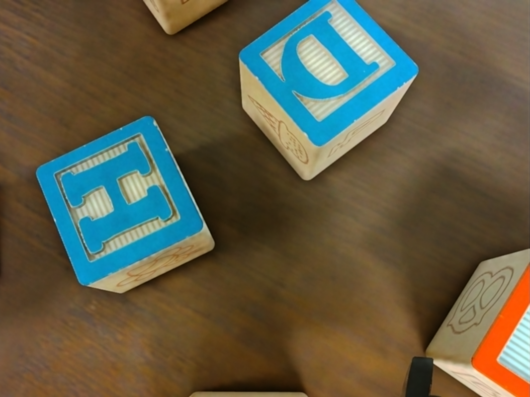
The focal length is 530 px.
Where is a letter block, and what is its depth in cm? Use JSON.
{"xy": [325, 99], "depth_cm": 11.7}
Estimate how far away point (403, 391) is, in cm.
8.3
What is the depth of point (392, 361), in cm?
13.1
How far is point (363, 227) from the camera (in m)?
0.14
